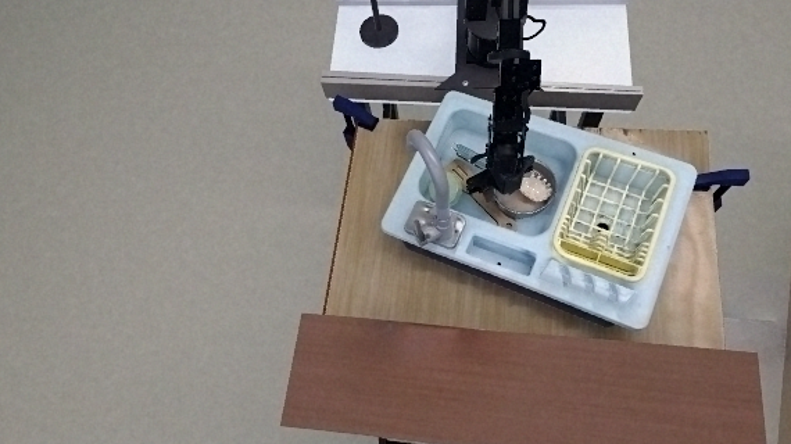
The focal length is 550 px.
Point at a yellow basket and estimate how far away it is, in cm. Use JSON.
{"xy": [605, 258], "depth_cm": 77.4}
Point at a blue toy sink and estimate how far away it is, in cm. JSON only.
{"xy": [414, 208], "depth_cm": 81.0}
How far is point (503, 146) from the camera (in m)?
0.689
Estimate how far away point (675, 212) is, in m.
0.778
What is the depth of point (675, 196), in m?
0.787
